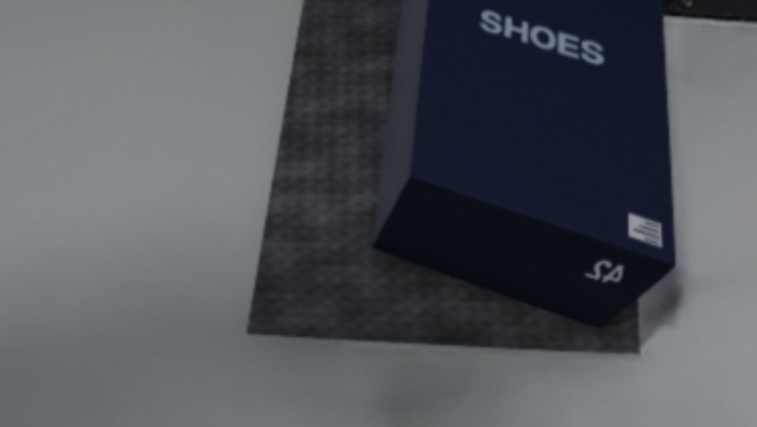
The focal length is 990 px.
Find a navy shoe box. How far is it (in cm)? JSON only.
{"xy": [472, 166], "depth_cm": 68.5}
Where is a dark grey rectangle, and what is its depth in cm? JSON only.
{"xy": [303, 295], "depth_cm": 76.4}
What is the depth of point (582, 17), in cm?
75.3
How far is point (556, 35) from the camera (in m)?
0.74
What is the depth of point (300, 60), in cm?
88.2
